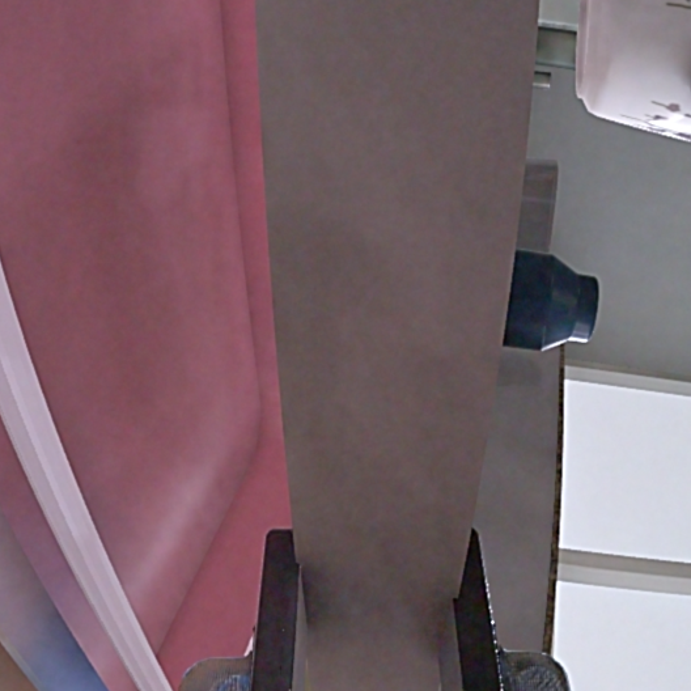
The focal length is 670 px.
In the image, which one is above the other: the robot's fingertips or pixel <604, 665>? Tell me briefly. In the image, the robot's fingertips are above pixel <604, 665>.
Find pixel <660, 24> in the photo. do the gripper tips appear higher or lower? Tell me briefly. The gripper tips are lower in the photo.
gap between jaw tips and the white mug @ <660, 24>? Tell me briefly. Straight-line range from the fingertips to the white mug @ <660, 24>: 20.4 cm.
